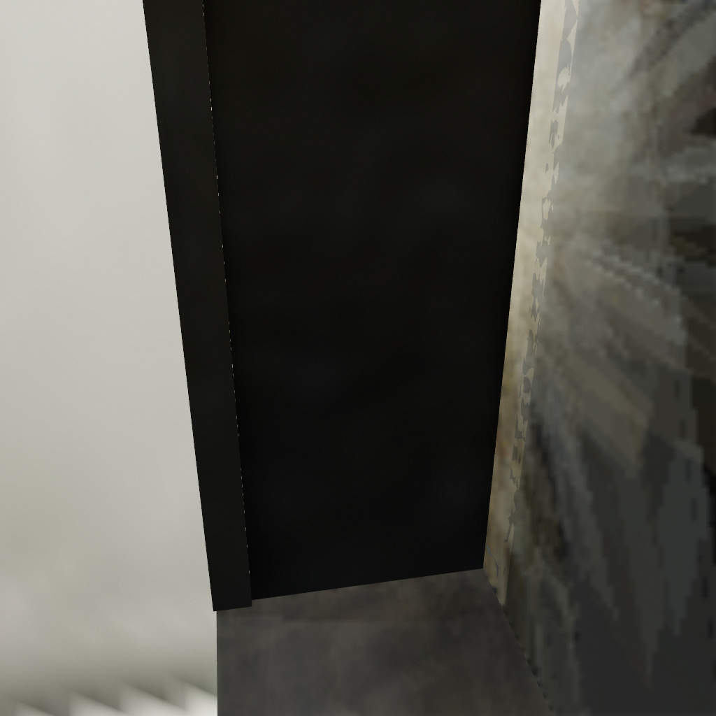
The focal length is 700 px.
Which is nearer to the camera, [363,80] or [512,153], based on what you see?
[363,80]

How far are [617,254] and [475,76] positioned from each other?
0.49 meters

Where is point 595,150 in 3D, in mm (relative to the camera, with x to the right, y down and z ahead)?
(398, -348, 1176)

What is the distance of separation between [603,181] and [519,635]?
3.678ft

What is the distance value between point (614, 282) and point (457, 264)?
0.45 meters

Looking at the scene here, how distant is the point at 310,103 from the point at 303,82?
0.04 metres

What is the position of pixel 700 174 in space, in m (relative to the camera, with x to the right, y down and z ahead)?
(0.448, -0.240, 0.915)

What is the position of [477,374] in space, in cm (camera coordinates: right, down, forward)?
(28.5, 3.9, 167.4)

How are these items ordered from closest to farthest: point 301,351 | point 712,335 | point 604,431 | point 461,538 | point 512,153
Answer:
1. point 712,335
2. point 604,431
3. point 512,153
4. point 301,351
5. point 461,538

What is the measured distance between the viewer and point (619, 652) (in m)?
1.23

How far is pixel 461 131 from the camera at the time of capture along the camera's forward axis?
4.633 ft

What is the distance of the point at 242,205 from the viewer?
4.587 feet

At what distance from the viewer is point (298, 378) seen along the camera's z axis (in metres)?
1.59

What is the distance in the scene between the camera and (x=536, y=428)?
4.959 feet

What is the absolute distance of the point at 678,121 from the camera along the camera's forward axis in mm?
952

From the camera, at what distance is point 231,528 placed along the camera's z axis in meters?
1.72

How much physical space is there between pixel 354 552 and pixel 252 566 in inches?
10.52

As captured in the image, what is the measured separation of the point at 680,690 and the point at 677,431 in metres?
0.40

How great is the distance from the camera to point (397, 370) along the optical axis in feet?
5.35

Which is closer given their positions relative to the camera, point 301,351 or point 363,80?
point 363,80

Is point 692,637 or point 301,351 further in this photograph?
point 301,351

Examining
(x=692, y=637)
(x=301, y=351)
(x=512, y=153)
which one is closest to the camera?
(x=692, y=637)

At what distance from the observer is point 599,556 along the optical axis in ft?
4.18
